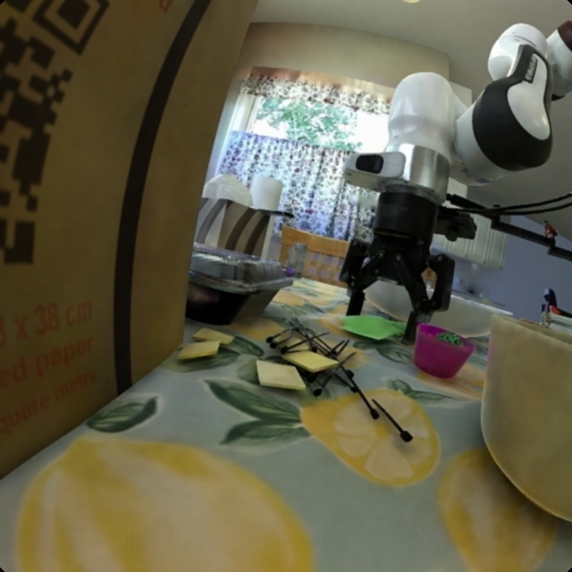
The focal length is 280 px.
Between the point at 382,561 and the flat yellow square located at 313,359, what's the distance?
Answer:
12.9 cm
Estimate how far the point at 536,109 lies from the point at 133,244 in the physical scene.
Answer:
35.8 cm
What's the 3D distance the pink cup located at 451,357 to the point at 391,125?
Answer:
27.5 cm
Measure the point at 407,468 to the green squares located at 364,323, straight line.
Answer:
21.8 cm
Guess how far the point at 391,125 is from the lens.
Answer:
28.7 cm
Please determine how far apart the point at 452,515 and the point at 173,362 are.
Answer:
14.5 cm
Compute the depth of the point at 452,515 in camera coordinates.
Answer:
5.7 cm
